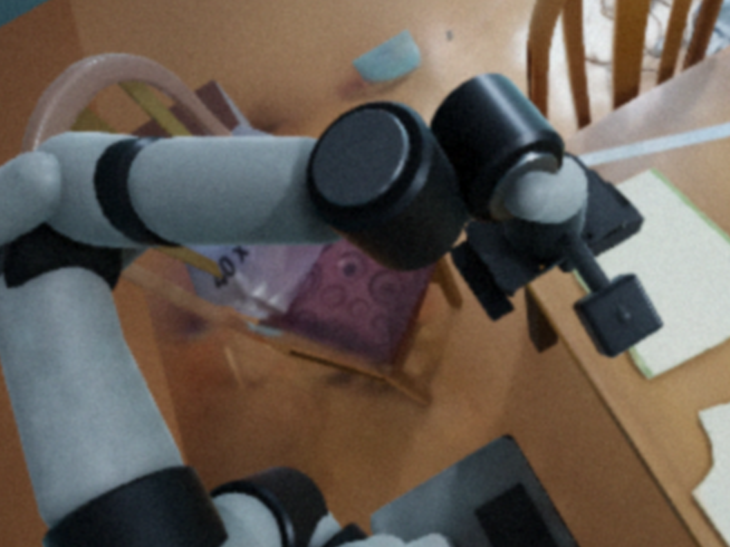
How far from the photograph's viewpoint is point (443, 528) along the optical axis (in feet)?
3.69

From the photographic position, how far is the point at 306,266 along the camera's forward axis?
123.1cm

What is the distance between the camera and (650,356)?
0.60m

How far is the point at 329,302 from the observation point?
121.7 cm

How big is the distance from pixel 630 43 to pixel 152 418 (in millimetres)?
996

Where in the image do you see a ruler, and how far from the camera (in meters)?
[601,155], 0.783 meters

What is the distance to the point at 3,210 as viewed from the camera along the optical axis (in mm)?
320

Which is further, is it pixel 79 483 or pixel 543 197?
pixel 79 483

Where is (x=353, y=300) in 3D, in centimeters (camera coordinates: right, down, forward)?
(-1.2, 7.4, 119.4)

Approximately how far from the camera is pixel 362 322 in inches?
45.60

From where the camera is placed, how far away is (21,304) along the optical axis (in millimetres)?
343

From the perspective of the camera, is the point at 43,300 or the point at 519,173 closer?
the point at 519,173

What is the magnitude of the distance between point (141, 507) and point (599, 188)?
0.36 m

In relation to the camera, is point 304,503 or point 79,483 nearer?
point 79,483

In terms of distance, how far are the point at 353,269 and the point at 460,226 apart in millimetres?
1002

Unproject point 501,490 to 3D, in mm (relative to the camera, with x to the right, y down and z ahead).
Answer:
(368, 579, 1109)

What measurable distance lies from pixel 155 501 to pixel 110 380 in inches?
3.43

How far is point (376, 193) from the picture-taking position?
0.20m
